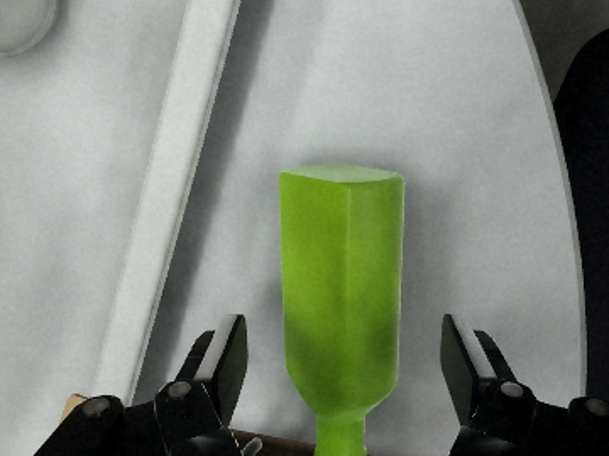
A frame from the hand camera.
Out of the surface at (587, 318) and the surface at (345, 257), closest to the camera is the surface at (345, 257).
The scene depth at the surface at (100, 22) is 17 centimetres.
Along the camera's viewing axis, the surface at (151, 215) is 17 centimetres out.
Of the surface at (608, 323) and the small green bottle @ (327, 215), the one sitting further away is the surface at (608, 323).
Along the camera's viewing axis, the surface at (19, 340) is 21 centimetres out.
The depth of the surface at (560, 385) is 21 centimetres.
